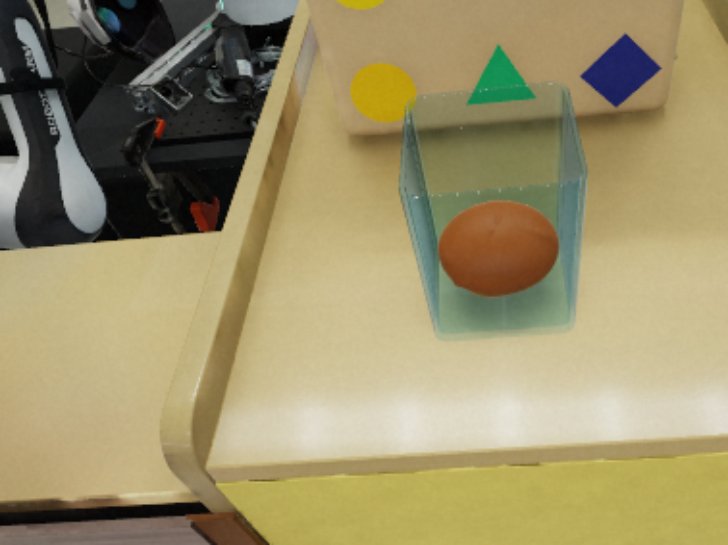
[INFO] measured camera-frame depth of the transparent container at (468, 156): 25.4 cm
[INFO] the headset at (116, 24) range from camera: 112.4 cm
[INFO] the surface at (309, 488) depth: 24.3 cm
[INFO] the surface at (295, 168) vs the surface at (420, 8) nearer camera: the surface at (420, 8)
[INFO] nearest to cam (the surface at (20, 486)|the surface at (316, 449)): the surface at (316, 449)
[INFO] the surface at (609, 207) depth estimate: 28.5 cm
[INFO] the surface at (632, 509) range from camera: 24.1 cm
